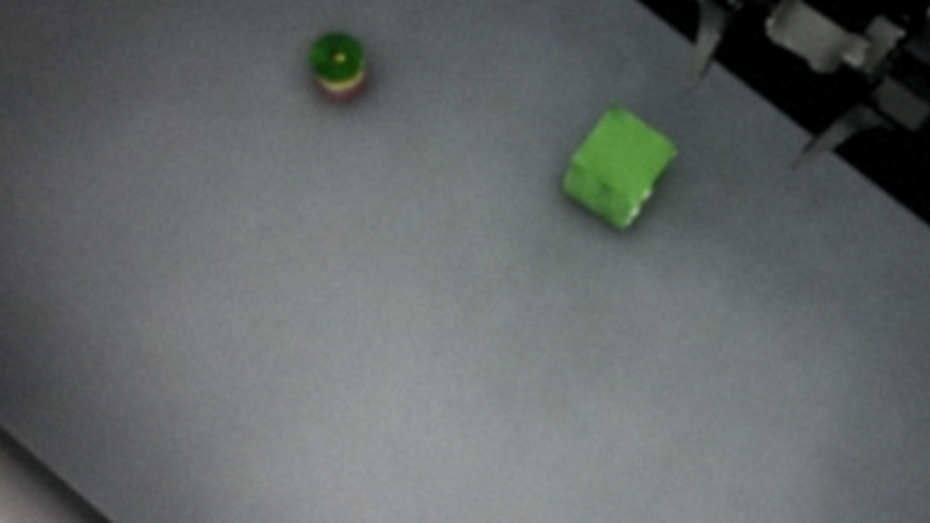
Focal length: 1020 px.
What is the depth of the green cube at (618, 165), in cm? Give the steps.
Actual size ≈ 8.2 cm
Edges: (589, 208), (646, 126)
Size in pixels = √((646 − 589)² + (208 − 126)²) = 100 px
Depth = focal length × actual size / size in pixels = 1020 × 8.2 / 100 = 83.6 cm
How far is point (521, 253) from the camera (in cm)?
82.7
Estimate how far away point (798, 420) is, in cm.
80.9
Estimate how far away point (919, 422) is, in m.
0.82
